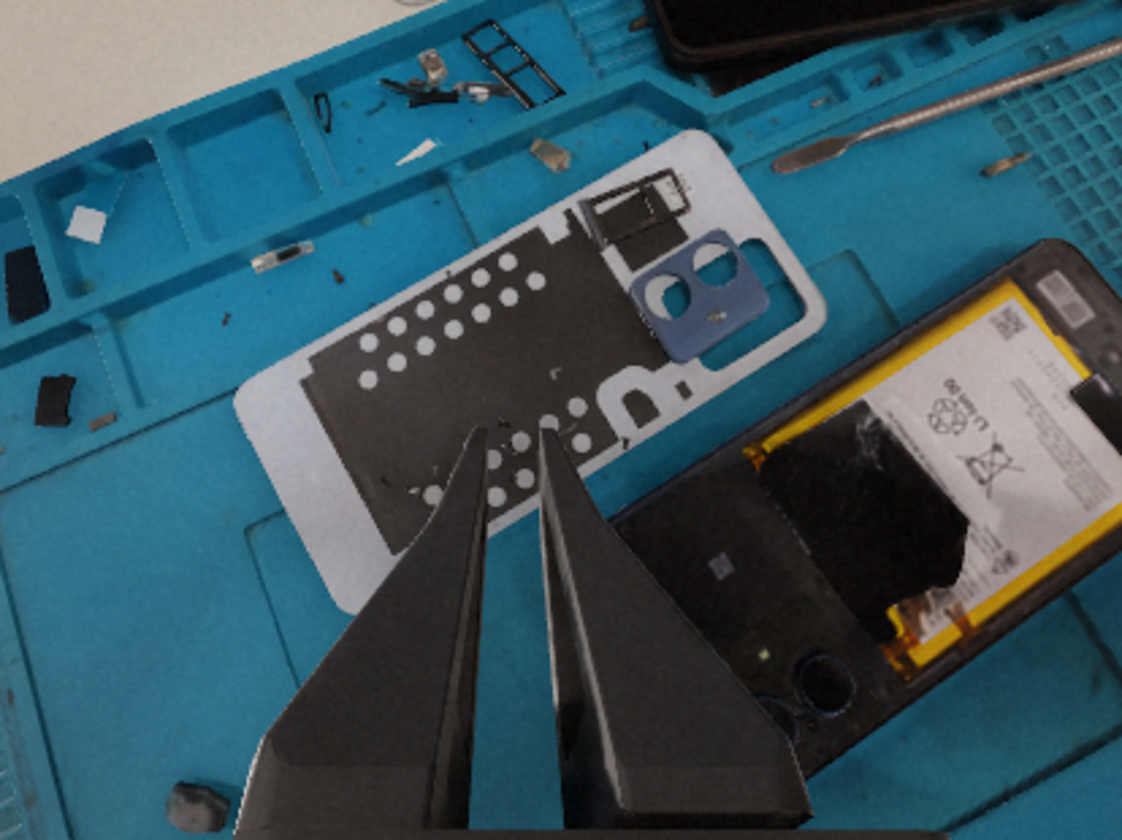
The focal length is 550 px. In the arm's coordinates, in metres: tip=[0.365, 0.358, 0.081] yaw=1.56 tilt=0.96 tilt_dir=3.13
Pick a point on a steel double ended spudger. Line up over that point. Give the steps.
Steel double ended spudger: pixel (1071, 63)
Where the gripper would land: (512, 448)
Gap right in the image ≈ 0.176 m
Gap up in the image ≈ 0.120 m
Image right, in the arm's axes = (cos(yaw), sin(yaw)) = (cos(1.56), sin(1.56)) = (0.011, 1.000)
Image up, in the arm's axes = (-sin(yaw), cos(yaw)) = (-1.000, 0.011)
Move = gap right · image right + gap up · image up = 0.176 · (0.011, 1.000) + 0.120 · (-1.000, 0.011) = (-0.118, 0.177) m
Goal = tip + move = (0.365, 0.358) + (-0.118, 0.177) = (0.247, 0.535) m
Length of the move = √((-0.118)² + 0.177²) = 0.213 m
Lined up before the move (within 0.02 m)? 0.213 ≥ 0.02, so no
